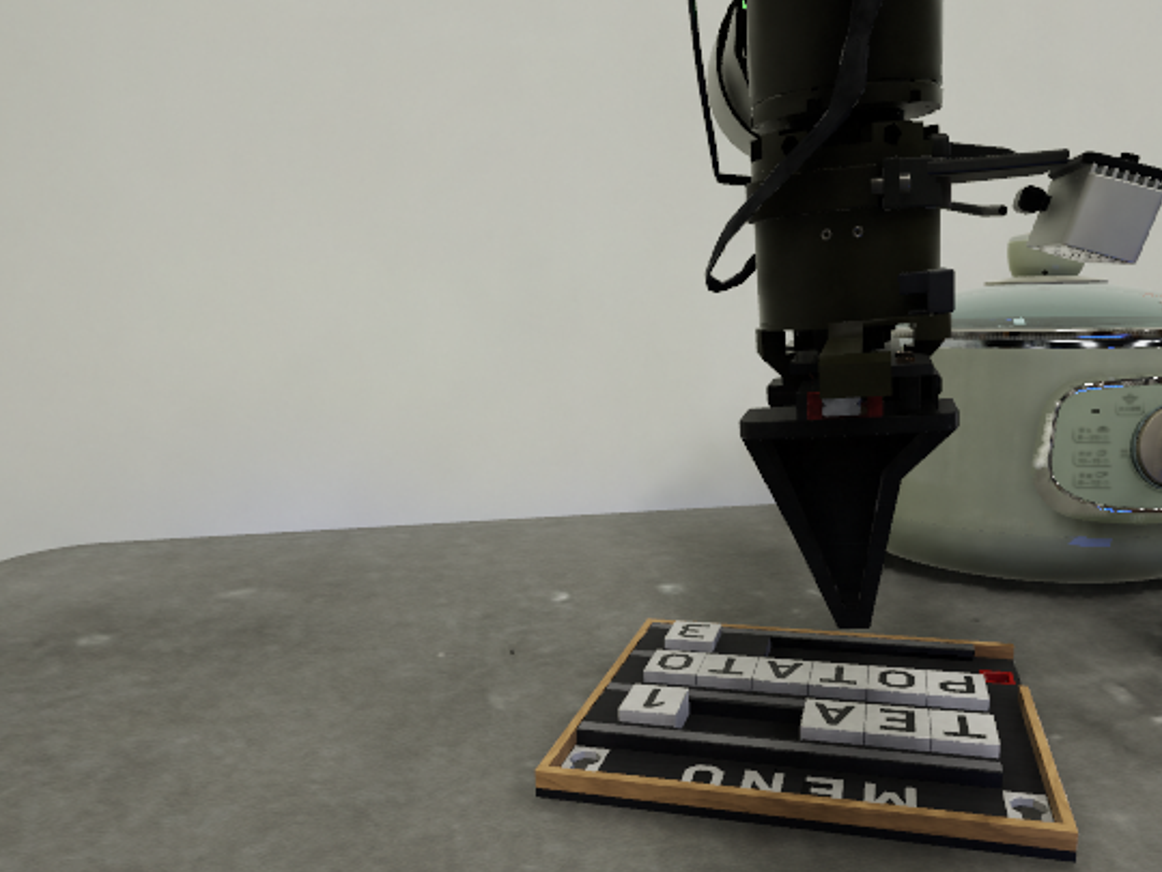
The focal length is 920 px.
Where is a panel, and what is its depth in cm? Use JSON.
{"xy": [844, 718], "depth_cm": 32.7}
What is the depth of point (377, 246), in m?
0.644
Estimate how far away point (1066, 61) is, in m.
0.693
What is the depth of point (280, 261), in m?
0.636
